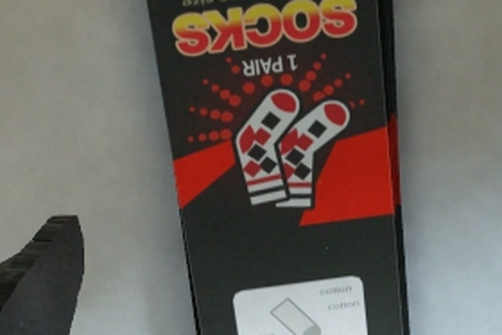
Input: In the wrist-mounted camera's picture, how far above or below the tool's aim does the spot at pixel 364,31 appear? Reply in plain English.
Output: Go 2.0 cm up.
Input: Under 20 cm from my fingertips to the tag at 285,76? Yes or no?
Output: Yes
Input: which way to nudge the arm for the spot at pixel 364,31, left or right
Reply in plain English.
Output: My answer: right.
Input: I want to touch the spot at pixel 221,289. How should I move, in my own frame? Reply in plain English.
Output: Go 1.9 cm to the left, 6.0 cm down and 6.9 cm forward.
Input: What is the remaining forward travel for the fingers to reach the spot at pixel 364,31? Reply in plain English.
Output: About 7.4 cm, forward only.
